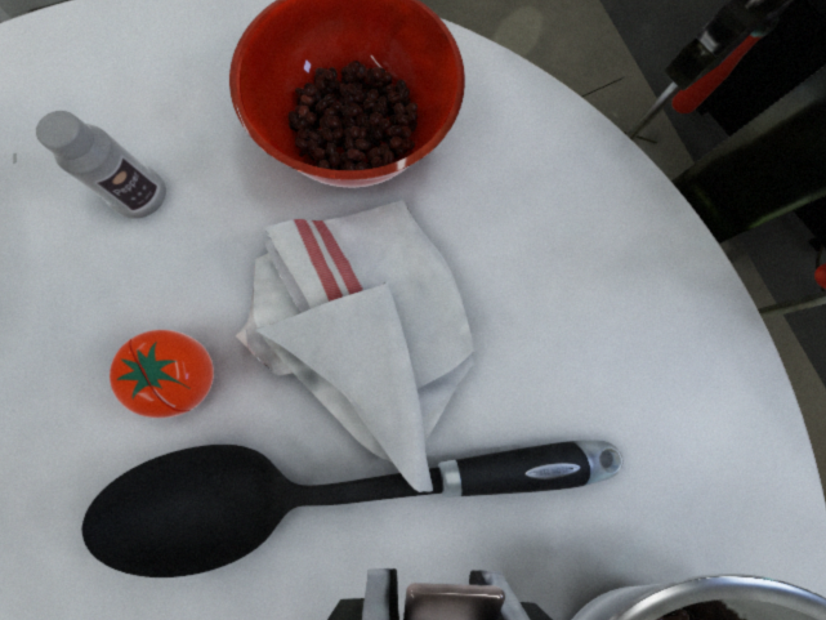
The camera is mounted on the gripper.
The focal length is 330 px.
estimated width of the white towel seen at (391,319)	16.9 cm
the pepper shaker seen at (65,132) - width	3.7 cm
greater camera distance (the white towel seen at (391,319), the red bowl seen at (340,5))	the red bowl
